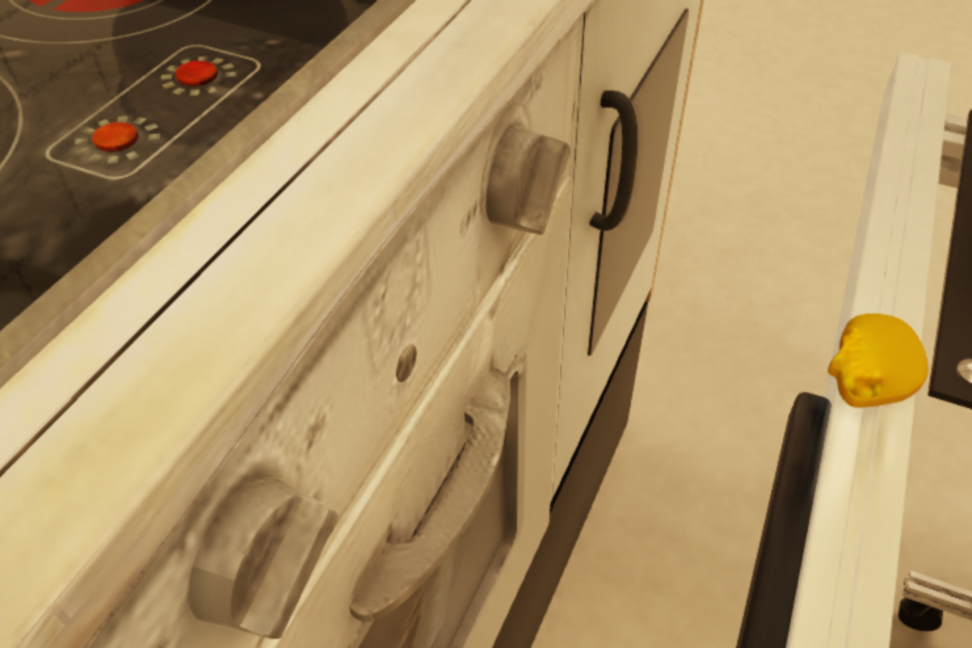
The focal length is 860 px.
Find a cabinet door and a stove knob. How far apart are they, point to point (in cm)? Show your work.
Cabinet door: pixel (613, 260), depth ≈ 60.9 cm
Stove knob: pixel (543, 163), depth ≈ 34.1 cm
Gap in the image plane ≈ 4.4 cm
Depth gap = 60.9 − 34.1 = 26.8 cm
Total distance = √(gap in the image plane² + depth gap²) = √(4.4² + 26.8²) = 27.2 cm
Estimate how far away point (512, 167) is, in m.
0.328
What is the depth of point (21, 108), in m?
0.250
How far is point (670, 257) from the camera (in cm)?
124.0
